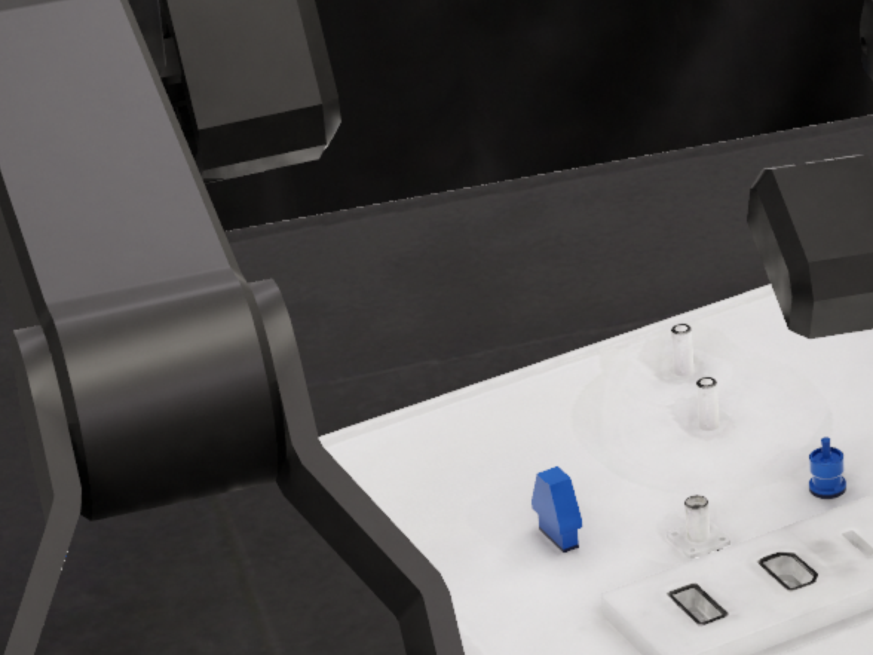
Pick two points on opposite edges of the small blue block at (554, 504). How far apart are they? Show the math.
Real size ~ 3.0 cm
Endpoints: (545, 471), (567, 551)
Size in the image = sqrt((567 - 545)**2 + (551 - 471)**2) = 83 px
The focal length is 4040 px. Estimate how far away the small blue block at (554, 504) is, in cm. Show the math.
Depth = focal length * real size / size in the image = 4040 * 3.0 / 83 = 146.0 cm
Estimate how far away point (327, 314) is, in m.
1.60
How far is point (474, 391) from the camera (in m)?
1.53
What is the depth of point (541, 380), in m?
1.54
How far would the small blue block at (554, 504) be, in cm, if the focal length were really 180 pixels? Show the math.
Depth = focal length * real size / size in the image = 180 * 3.0 / 83 = 6.5 cm
